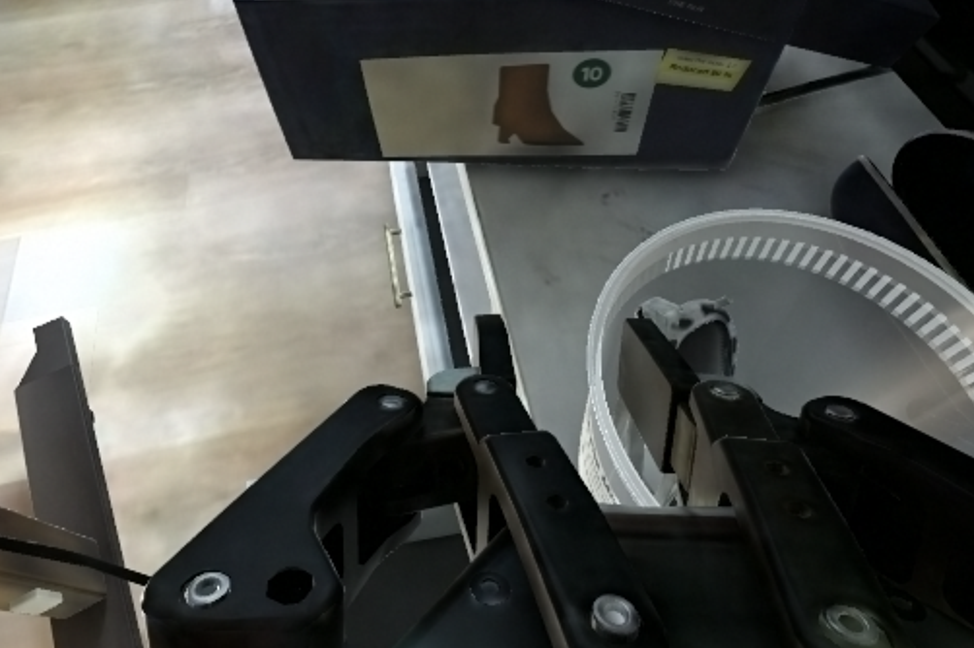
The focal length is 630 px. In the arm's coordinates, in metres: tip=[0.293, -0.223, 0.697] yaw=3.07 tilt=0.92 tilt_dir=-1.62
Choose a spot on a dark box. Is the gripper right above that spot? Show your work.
Dark box: at (464, 105)
Where the gripper would land: (483, 603)
Offset right in the image ~ -0.025 m
Offset up in the image ~ 0.192 m
Image right, in the arm's axes = (cos(yaw), sin(yaw)) = (cos(3.07), sin(3.07)) = (-0.997, 0.072)
Image up, in the arm's axes = (-sin(yaw), cos(yaw)) = (-0.072, -0.997)
Move = offset right * image right + offset up * image up = -0.025 * (-0.997, 0.072) + 0.192 * (-0.072, -0.997) = (0.011, -0.193) m
Target = tip + move = (0.293, -0.223) + (0.011, -0.193) = (0.304, -0.416) m
Distance to move = sqrt(0.011**2 + (-0.193)**2) = 0.193 m
Lined up (within 0.02 m)? 0.193 >= 0.02, so no
